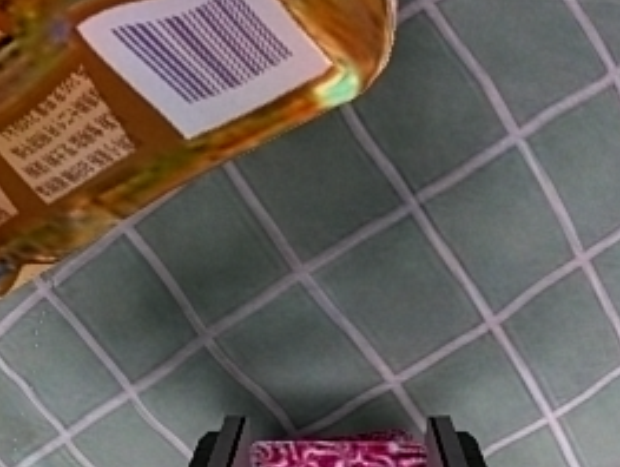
How far back from the lens is the golden brown snack package at x=64, y=90? [cm]
about 12.2 centimetres
please estimate depth for the spot at x=505, y=428
[cm]
about 18.9 centimetres
What's the distance between the golden brown snack package at x=64, y=90 and the spot at x=524, y=57? [cm]
about 12.5 centimetres
Who is nearer to the camera, the spot at x=210, y=79 or the spot at x=524, y=57?
the spot at x=210, y=79
how far away is the spot at x=60, y=119 from the spot at x=505, y=428
[cm]
about 17.2 centimetres
How far does the spot at x=354, y=185 lie from the point of view of this shot? [cm]
about 16.9 centimetres
